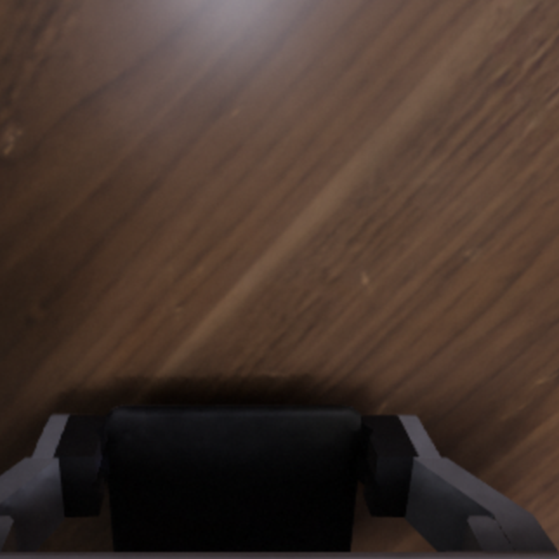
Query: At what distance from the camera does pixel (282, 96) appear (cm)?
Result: 13 centimeters
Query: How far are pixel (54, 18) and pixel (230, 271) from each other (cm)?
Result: 8 centimeters
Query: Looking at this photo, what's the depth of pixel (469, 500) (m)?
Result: 0.12 meters
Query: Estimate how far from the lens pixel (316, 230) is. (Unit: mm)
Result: 148 millimeters
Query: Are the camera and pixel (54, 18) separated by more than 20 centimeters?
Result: no
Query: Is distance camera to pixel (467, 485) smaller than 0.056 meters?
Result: no
